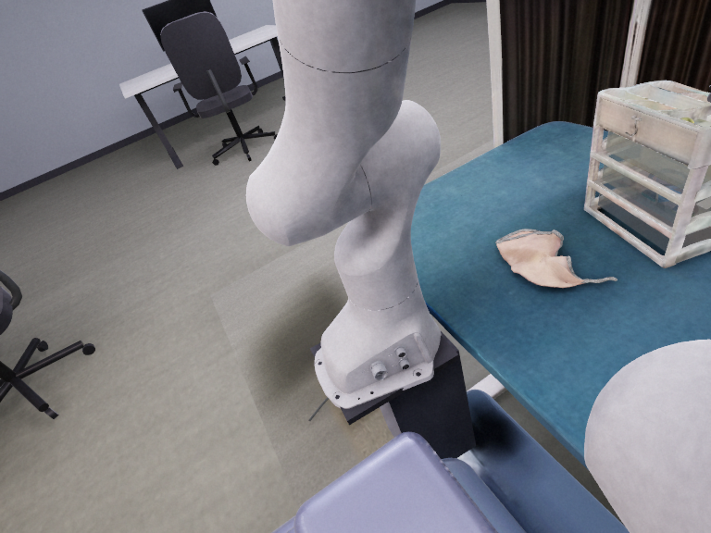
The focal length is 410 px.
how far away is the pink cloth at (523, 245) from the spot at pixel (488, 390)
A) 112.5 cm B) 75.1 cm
B) 75.1 cm
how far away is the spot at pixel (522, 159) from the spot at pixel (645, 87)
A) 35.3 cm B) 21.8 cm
A) 35.3 cm
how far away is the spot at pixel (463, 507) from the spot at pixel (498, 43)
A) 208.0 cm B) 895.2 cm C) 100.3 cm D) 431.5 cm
C) 100.3 cm
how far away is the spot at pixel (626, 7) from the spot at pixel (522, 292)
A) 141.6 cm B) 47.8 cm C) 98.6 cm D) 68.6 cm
C) 98.6 cm
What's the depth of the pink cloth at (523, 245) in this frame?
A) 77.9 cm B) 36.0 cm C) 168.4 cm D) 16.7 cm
A) 77.9 cm
